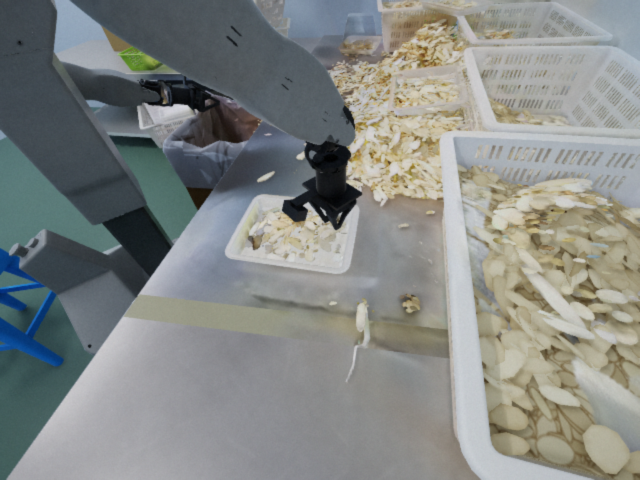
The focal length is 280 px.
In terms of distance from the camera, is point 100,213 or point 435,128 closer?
point 435,128

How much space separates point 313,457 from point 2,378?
1628 millimetres

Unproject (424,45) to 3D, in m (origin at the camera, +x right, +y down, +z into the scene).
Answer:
(0.361, -0.672, 0.968)

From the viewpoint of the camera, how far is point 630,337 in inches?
12.70

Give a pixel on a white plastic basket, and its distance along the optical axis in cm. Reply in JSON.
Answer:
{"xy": [596, 65], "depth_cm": 82.4}

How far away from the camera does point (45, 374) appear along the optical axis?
121.3 centimetres

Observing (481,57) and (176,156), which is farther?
(176,156)

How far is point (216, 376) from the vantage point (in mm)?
455

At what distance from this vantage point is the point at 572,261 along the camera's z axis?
0.38 meters

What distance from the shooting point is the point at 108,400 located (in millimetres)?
440

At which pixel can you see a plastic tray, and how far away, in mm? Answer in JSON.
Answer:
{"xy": [246, 253], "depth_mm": 622}

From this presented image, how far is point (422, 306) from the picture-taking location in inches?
20.34

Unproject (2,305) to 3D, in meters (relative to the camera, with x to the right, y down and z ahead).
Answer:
(-1.656, 0.342, 1.461)

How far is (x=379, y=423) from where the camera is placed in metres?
0.40

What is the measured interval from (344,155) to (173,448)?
1.697 ft

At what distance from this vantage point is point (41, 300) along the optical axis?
146.9 cm

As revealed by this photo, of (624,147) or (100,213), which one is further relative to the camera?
(100,213)

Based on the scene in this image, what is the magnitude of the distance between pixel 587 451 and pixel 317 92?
464mm

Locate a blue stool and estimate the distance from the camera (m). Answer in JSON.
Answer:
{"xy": [21, 344], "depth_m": 1.104}

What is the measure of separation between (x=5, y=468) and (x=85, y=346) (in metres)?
0.60
